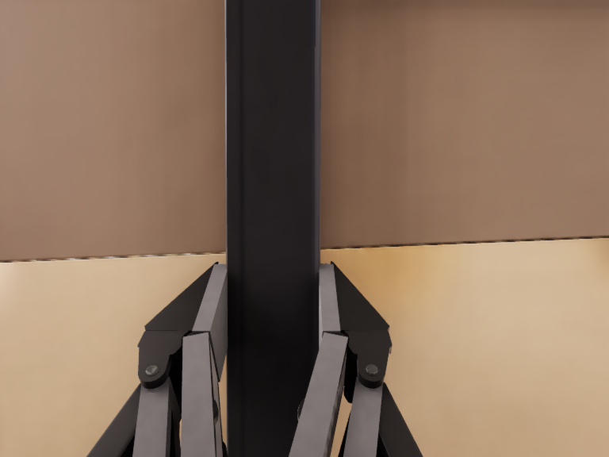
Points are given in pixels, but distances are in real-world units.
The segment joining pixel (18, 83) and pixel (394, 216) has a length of 20.0 cm.
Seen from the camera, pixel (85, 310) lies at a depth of 18.8 cm.
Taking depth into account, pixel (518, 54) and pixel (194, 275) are 19.7 cm apart.
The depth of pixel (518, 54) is 18.4 cm.
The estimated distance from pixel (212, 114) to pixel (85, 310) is 11.8 cm.
